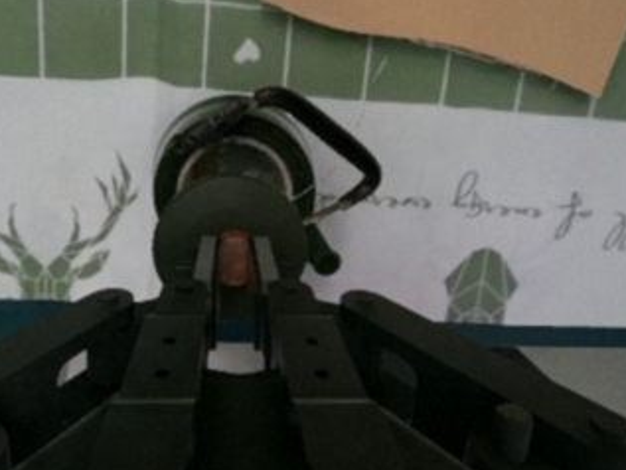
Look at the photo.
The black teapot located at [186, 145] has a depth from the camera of 0.178 m.
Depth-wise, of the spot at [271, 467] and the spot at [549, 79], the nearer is the spot at [271, 467].
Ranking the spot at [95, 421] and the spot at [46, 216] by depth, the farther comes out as the spot at [46, 216].
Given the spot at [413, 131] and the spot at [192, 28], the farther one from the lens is the spot at [413, 131].
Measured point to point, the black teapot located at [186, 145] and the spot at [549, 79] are 0.226 m apart.
